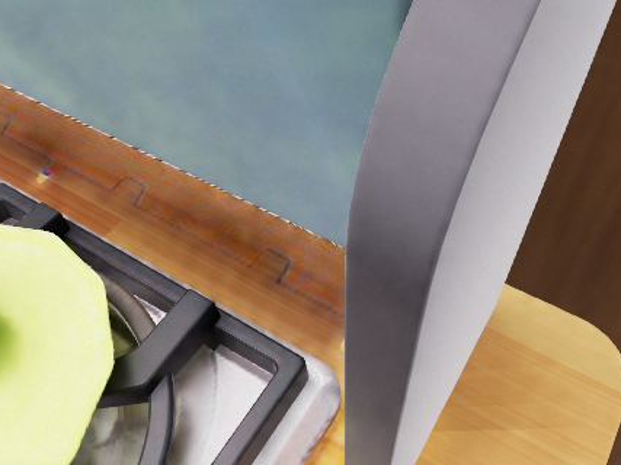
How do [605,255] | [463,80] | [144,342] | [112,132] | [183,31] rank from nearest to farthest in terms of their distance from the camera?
[463,80] < [183,31] < [144,342] < [112,132] < [605,255]

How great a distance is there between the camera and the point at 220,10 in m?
0.10

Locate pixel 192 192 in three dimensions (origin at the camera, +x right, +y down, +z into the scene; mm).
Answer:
(-47, -16, 239)

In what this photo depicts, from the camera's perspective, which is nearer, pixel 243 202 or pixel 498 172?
pixel 498 172

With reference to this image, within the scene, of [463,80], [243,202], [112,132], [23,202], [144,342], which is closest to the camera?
[463,80]

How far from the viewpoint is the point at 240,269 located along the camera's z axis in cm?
21.5

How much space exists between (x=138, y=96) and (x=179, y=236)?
0.08 metres

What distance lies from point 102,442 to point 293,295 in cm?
7.7

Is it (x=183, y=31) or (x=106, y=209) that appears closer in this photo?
(x=183, y=31)

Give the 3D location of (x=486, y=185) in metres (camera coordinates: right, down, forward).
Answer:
(0.020, -0.005, 0.067)

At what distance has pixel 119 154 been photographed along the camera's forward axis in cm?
25.4

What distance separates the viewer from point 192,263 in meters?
0.22

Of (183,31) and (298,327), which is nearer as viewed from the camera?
(183,31)

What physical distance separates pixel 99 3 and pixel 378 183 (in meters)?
0.09

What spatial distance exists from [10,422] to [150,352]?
3.7 cm

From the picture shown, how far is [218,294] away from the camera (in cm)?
20.9

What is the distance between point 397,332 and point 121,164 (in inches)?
8.02

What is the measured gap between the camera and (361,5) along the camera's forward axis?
84 millimetres

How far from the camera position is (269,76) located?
0.11 metres

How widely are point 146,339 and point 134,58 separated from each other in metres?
0.07

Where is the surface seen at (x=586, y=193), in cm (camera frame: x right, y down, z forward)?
(14.8, -2.1, 32.3)

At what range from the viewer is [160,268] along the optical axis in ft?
0.71

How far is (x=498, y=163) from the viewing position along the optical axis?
67 mm
